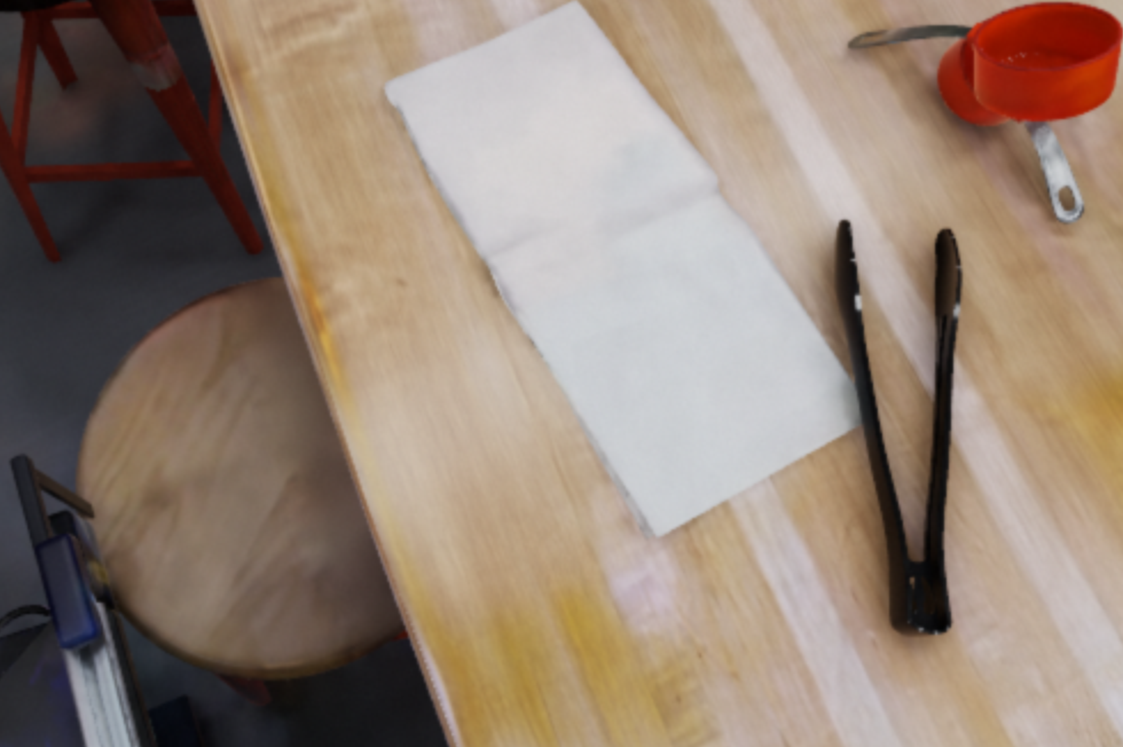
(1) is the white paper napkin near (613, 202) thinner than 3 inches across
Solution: No
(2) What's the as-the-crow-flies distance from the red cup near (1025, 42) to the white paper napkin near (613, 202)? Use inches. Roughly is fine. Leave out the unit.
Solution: 10
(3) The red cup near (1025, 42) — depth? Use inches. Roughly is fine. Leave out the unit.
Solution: 25
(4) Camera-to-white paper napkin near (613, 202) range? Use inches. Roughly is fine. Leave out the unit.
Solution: 25
